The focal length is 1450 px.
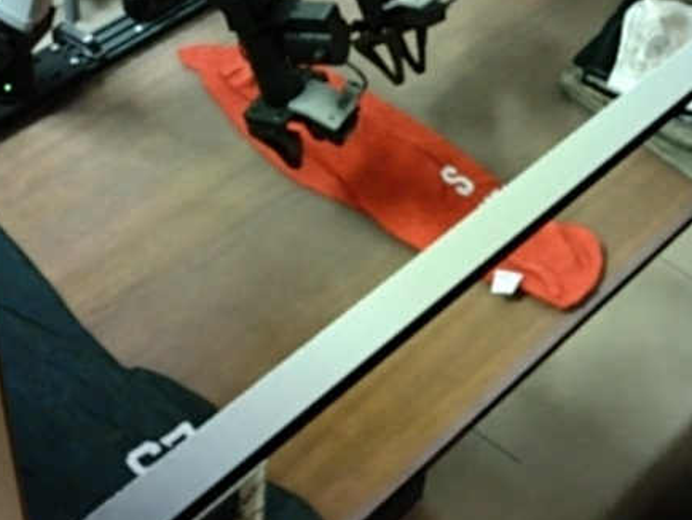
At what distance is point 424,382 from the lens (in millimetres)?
1669

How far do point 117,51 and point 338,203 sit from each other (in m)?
0.40

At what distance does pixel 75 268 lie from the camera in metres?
1.76

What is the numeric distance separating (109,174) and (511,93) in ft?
1.88

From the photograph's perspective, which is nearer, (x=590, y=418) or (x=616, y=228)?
(x=616, y=228)

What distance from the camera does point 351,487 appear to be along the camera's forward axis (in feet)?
5.13

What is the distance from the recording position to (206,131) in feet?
6.35

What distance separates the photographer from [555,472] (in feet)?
8.22

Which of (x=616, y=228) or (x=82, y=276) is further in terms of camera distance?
(x=616, y=228)

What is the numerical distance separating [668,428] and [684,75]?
1.24 metres

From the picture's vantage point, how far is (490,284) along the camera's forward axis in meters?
1.78

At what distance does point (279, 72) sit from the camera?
170.4cm

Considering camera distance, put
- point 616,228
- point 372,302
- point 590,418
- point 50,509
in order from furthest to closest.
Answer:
point 590,418
point 616,228
point 50,509
point 372,302

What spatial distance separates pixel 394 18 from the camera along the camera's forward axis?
1888 mm

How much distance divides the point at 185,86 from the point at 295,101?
1.022ft

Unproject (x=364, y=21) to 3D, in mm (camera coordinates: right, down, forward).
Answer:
(24, -310, 1883)

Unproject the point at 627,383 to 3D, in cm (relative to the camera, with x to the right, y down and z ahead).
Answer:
(52.1, 22.9, 265.1)
